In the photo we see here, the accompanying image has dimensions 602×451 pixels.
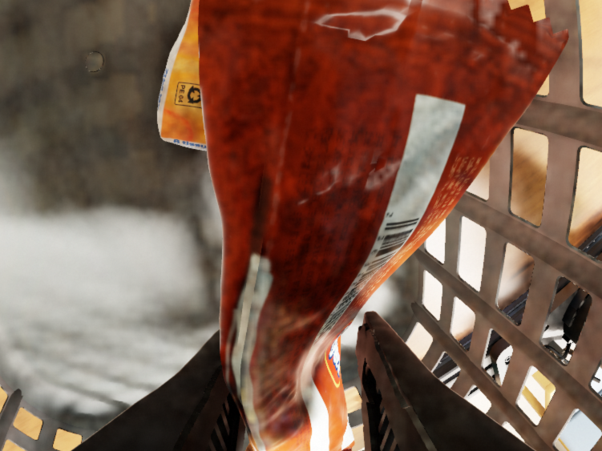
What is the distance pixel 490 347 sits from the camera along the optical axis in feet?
0.776

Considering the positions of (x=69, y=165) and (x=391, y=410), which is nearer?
(x=391, y=410)

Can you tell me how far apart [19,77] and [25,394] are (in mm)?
167

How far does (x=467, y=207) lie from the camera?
0.114 m

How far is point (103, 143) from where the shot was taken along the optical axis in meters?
0.125

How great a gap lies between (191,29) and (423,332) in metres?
0.232

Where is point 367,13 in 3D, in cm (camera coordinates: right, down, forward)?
(0.7, -2.3, 3.4)

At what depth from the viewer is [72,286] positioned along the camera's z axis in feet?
0.474

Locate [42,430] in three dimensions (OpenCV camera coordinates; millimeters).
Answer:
(-147, 114, 144)

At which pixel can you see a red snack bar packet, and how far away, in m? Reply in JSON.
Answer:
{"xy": [408, 70], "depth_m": 0.038}

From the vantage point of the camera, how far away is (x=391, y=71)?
0.124ft

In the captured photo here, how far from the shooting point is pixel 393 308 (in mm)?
182

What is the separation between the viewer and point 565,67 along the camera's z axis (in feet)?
0.202

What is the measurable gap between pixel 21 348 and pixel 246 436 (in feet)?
0.439

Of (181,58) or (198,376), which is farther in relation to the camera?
(181,58)

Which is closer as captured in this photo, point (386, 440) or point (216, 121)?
point (216, 121)

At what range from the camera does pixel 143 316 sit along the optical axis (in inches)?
6.23
